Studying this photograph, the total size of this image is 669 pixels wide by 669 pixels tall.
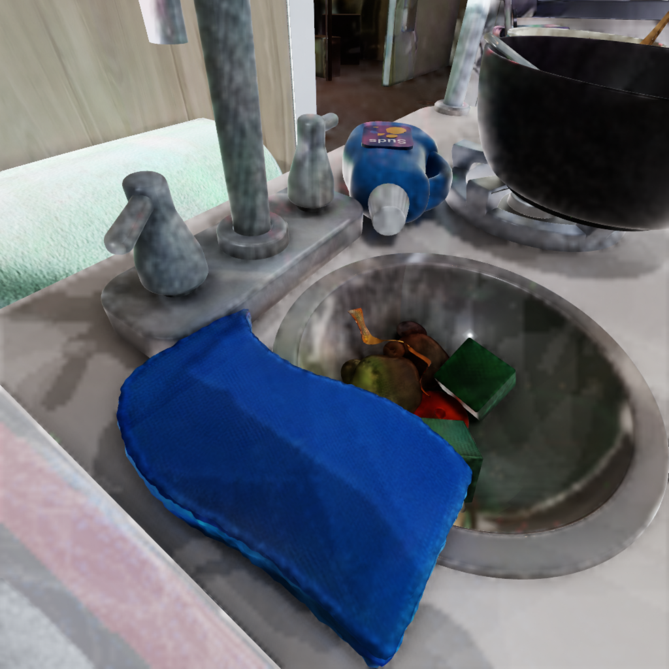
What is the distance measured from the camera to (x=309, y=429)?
11.2cm

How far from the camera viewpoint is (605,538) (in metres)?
0.110

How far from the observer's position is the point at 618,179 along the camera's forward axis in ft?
0.512

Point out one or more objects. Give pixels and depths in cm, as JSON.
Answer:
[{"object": "orange-brown curved strip", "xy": [363, 330], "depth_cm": 19.5}, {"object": "dark green block", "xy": [478, 380], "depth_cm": 18.6}]

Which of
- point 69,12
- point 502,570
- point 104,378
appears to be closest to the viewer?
point 502,570

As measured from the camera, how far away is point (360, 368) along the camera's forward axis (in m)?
0.193

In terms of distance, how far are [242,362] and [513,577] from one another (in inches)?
4.26

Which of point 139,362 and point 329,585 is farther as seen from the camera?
point 139,362

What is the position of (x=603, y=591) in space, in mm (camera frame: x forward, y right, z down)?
(102, 78, 74)

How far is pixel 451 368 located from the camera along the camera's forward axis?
194mm

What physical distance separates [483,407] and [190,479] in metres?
0.146

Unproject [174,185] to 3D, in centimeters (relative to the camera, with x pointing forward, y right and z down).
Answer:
(50.2, -22.7, -21.1)

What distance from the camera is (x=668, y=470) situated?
0.417 feet

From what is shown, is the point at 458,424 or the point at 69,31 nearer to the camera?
the point at 458,424

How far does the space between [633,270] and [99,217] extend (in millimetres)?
523

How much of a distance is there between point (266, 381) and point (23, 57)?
0.599 meters

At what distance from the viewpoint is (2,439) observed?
0.036m

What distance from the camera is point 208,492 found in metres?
0.095
